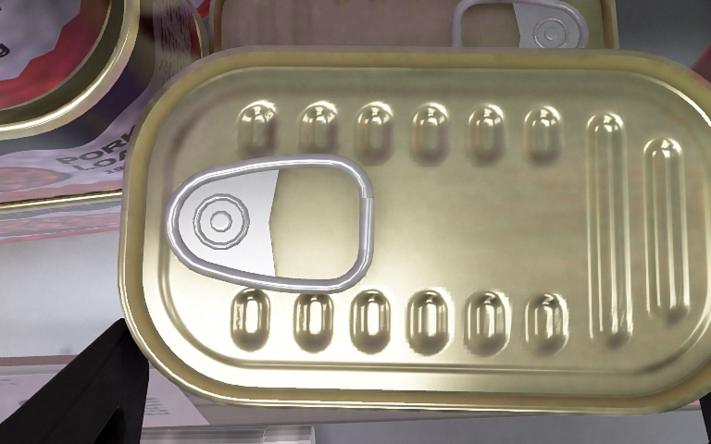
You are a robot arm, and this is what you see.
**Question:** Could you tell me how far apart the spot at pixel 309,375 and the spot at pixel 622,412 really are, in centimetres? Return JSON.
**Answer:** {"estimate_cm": 4.7}

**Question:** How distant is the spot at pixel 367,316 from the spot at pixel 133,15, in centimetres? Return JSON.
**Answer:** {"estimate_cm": 6.2}

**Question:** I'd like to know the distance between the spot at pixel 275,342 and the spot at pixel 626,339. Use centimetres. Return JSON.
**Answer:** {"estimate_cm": 5.4}

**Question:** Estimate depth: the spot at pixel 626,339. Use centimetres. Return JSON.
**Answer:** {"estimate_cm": 11.5}

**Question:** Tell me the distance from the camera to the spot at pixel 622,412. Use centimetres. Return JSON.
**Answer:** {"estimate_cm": 11.0}

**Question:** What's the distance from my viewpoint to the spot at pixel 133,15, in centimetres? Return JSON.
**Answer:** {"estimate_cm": 12.1}

